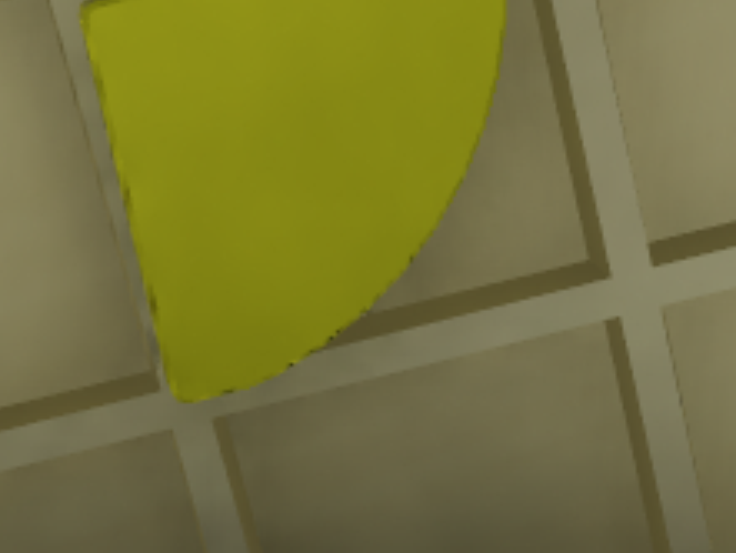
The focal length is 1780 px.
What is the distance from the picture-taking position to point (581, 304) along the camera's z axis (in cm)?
11.4

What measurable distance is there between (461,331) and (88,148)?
2.6 cm

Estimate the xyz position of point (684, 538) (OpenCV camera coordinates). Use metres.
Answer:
(0.020, 0.017, 0.119)

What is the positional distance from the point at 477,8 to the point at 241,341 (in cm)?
2.4

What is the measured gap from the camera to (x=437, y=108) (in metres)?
0.11

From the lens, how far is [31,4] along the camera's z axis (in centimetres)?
10.9

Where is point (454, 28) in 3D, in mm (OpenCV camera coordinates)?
(5, -15, 106)

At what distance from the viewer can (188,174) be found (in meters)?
0.10

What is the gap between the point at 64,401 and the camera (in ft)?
0.38

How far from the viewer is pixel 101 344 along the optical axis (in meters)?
0.12

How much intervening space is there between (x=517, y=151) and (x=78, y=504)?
0.04 m

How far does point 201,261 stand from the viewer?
0.11 m

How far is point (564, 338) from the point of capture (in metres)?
0.12

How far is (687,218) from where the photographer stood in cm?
11.6

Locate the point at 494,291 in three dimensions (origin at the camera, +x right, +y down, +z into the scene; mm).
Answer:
(8, 1, 115)
